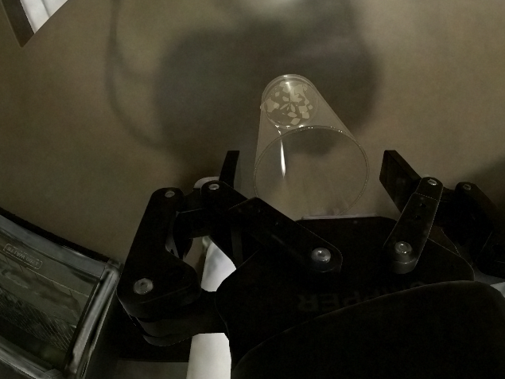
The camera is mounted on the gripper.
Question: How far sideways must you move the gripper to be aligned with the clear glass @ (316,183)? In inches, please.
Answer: right: 0.5 in

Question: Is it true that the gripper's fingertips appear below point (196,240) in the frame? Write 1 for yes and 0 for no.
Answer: 0

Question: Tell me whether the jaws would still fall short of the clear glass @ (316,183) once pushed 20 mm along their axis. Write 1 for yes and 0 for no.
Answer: 1

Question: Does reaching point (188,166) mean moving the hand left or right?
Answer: left

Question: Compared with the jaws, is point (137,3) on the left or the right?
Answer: left

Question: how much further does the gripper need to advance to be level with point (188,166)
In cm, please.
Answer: roughly 15.1 cm

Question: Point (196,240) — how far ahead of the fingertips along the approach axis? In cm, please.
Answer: roughly 15.8 cm

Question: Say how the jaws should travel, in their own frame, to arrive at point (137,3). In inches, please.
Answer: left: 6.5 in, then up: 4.5 in, then forward: 5.5 in

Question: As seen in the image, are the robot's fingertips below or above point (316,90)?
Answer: below

